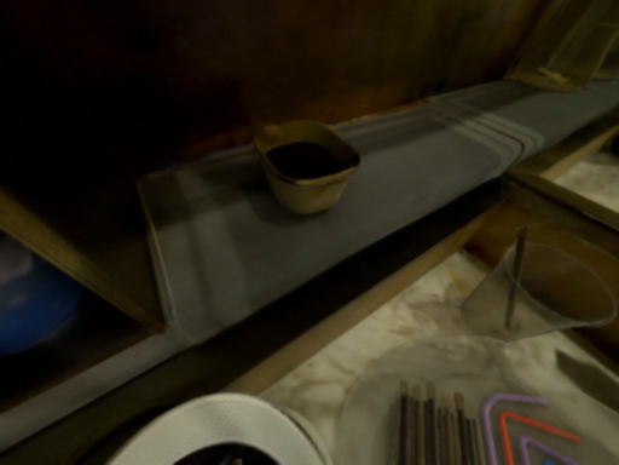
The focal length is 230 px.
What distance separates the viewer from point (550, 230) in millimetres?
296

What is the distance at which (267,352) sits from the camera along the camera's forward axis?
7.08 inches

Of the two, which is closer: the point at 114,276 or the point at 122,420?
the point at 114,276

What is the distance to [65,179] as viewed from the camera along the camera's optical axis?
3.92 inches

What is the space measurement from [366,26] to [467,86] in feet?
1.116

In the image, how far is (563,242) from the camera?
28.9 centimetres

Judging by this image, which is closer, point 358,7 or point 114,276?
point 114,276

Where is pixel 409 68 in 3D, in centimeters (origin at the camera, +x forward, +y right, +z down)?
(35.9, 15.8, -25.9)

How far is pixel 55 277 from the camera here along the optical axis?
0.129 metres

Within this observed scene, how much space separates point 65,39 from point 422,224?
0.357 metres

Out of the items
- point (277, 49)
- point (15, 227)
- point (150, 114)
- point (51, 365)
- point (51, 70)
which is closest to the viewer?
point (15, 227)

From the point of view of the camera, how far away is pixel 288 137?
21.9cm

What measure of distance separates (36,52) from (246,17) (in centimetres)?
15.7

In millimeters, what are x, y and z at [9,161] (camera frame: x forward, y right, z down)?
(71, -93, -22)

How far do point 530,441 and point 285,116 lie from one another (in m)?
0.452

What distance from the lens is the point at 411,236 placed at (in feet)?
0.868

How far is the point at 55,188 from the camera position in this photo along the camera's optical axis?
0.088 metres
